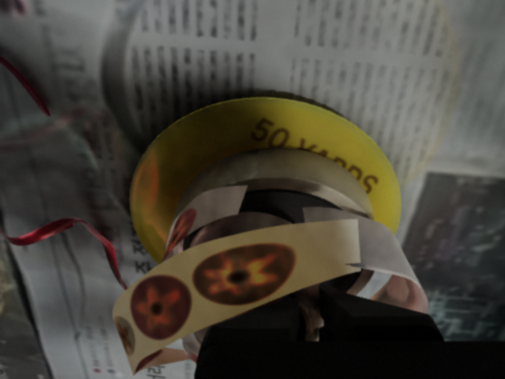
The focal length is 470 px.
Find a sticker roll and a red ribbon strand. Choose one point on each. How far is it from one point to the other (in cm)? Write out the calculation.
Sticker roll: pixel (236, 274), depth ~ 13.6 cm
Red ribbon strand: pixel (24, 239), depth ~ 19.7 cm
Gap across the image ~ 9.7 cm
Depth gap = 19.7 - 13.6 = 6.1 cm
Total distance = sqrt(gap across the image**2 + depth gap**2) = sqrt(9.7**2 + 6.1**2) = 11.5 cm
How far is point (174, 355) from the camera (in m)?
0.184
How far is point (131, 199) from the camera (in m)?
0.202
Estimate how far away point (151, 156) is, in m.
0.189
